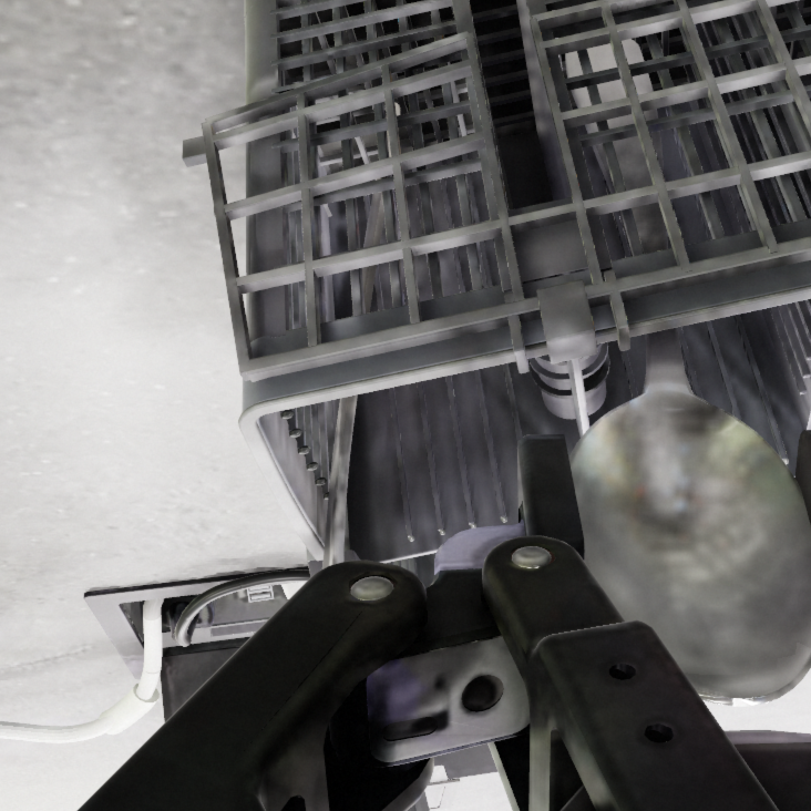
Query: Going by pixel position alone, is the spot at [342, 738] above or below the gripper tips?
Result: In the image, the spot at [342, 738] is below the gripper tips.
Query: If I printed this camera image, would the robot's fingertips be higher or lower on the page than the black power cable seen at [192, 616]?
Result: In the camera image, the robot's fingertips appear higher than the black power cable seen at [192, 616].
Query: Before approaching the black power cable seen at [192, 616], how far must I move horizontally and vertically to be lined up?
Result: Approximately 0.177 m to the left and 0.213 m down.
